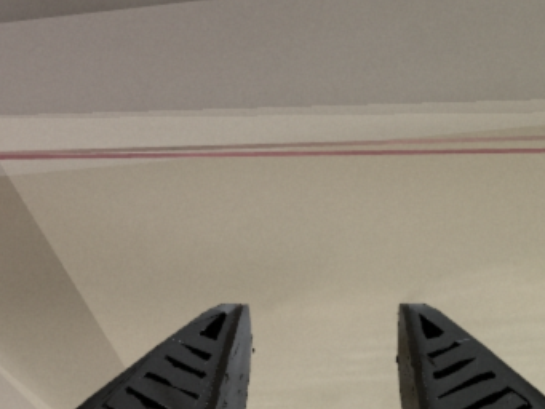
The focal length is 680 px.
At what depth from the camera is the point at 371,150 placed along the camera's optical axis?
0.282 ft

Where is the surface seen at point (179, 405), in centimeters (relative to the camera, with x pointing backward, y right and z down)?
(-8.0, -1.0, 2.3)

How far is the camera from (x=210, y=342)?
89 mm

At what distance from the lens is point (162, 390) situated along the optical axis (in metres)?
0.082

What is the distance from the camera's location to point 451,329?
87 mm

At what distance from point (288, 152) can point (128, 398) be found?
0.035m

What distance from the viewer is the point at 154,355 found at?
0.287 feet

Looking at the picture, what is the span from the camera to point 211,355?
87 mm

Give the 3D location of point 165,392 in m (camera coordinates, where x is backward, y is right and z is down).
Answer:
(-0.082, -0.012, 0.022)

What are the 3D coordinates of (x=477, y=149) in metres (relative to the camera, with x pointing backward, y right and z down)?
(-0.085, 0.026, -0.007)

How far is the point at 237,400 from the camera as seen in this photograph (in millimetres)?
93

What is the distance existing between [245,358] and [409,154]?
37 mm

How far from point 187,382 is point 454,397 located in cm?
3.1

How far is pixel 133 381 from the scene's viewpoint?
0.275 ft

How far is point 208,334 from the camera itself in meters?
0.093
